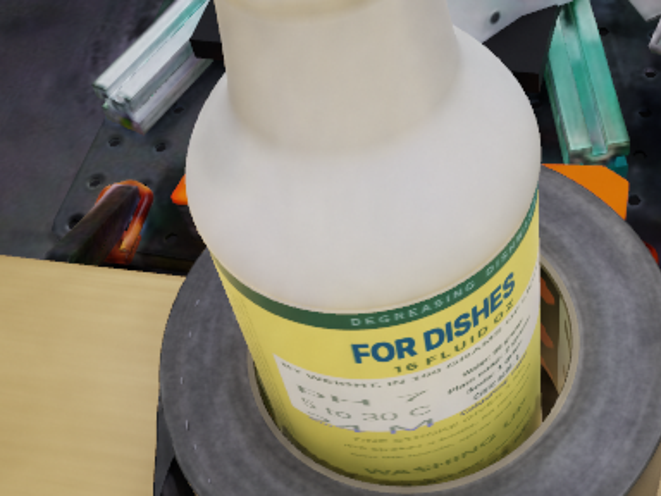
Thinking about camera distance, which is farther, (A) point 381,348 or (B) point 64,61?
(B) point 64,61

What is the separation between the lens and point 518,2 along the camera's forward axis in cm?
50.6

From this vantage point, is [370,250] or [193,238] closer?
[370,250]

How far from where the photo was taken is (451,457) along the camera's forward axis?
0.25 m

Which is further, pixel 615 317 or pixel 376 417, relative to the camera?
pixel 615 317

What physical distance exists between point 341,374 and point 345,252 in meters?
0.04

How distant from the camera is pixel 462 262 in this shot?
0.642 feet

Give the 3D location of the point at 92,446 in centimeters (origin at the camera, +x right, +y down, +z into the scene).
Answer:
(-7.0, 5.8, 32.4)

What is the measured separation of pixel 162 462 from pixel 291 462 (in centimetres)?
3.1

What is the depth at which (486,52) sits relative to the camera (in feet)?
0.69

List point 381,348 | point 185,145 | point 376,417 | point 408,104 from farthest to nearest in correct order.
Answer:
point 185,145
point 376,417
point 381,348
point 408,104

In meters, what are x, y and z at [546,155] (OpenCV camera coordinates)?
(0.099, -0.042, 0.505)

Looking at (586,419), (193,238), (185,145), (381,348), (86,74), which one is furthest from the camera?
(86,74)

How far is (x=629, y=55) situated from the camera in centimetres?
53.4

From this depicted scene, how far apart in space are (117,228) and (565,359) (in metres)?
0.27

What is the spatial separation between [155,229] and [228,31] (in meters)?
0.34

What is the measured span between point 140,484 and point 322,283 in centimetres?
14.5

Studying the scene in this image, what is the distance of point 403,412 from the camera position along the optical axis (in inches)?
9.03

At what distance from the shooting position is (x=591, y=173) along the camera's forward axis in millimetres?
456

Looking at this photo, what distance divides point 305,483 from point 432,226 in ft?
0.29

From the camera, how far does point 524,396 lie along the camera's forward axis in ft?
0.84

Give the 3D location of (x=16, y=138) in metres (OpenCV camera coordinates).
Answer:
(-0.166, -0.058, 0.584)

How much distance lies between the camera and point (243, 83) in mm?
184
